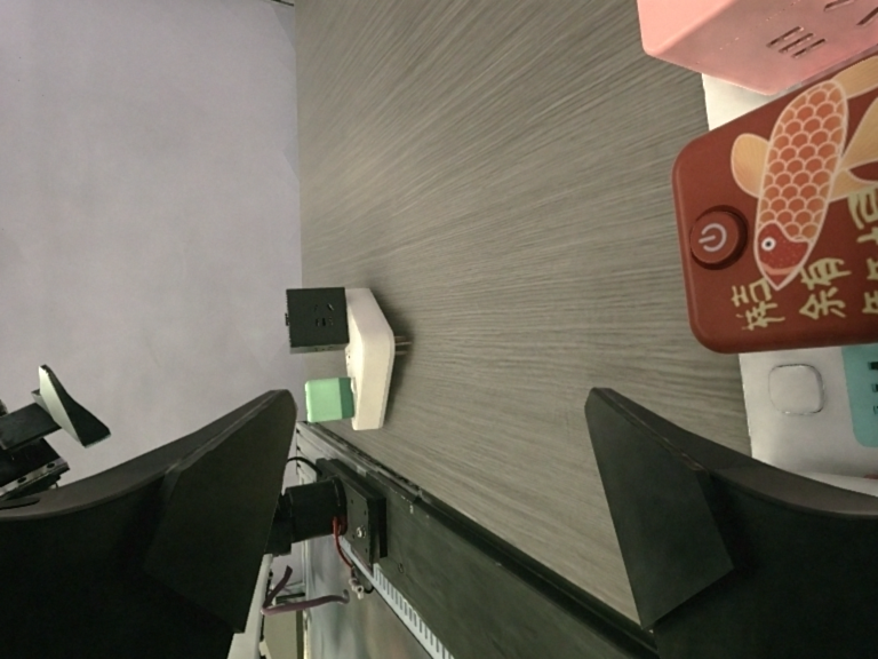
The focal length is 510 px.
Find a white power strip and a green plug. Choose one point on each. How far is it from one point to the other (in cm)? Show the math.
White power strip: pixel (366, 362), depth: about 45.7 cm
Green plug: pixel (328, 407), depth: about 50.2 cm
Gap across the image: about 6.5 cm
Depth gap = 50.2 - 45.7 = 4.5 cm
Distance = sqrt(gap across the image^2 + depth gap^2) = sqrt(6.5^2 + 4.5^2) = 7.9 cm
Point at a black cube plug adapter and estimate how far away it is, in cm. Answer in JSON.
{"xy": [305, 328], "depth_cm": 50.1}
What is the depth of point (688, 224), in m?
0.132
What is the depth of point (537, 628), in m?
0.327
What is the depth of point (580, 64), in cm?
28.3
